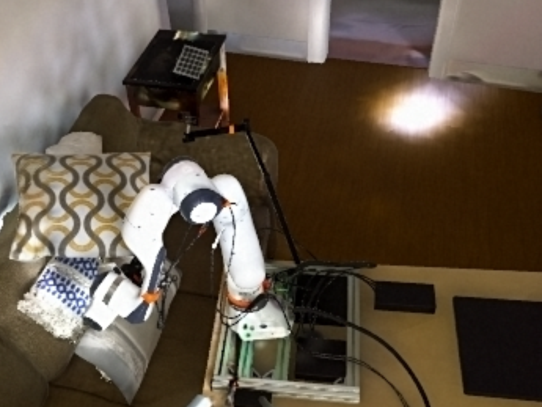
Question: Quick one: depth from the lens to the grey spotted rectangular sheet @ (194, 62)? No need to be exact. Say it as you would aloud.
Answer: Three hundred fifty-two centimetres.

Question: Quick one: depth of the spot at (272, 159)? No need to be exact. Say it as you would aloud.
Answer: Two hundred ninety-two centimetres.

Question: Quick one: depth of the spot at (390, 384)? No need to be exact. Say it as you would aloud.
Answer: Two hundred two centimetres.

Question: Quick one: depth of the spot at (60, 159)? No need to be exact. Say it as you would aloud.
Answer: Two hundred twenty centimetres.

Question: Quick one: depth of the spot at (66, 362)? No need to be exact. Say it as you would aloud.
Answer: Two hundred forty-one centimetres.

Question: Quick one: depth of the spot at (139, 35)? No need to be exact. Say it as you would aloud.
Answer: Three hundred sixty-one centimetres.

